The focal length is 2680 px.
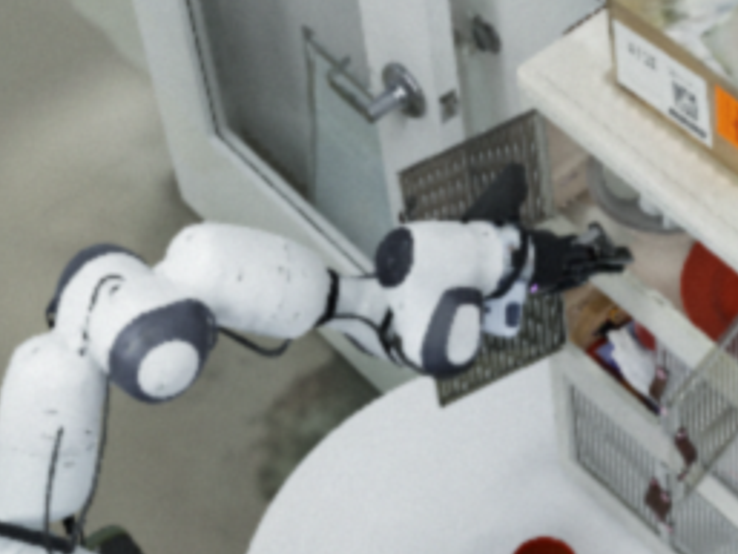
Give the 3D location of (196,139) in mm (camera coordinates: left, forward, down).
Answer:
(314, 4896, -251)

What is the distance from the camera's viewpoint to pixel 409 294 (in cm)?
299.8

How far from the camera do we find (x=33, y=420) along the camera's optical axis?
9.203ft

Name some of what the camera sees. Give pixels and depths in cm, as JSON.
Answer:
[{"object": "grey round container", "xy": [624, 208], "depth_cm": 338.5}]

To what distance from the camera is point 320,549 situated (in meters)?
3.774

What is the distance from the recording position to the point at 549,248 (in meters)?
3.101

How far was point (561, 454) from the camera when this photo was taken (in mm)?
3778

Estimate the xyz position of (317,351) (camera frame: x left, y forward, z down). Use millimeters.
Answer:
(95, 4927, 137)

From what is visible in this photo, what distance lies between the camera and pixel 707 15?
299.4 centimetres

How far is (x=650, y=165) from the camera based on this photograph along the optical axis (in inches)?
120.71

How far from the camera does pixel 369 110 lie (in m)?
3.909
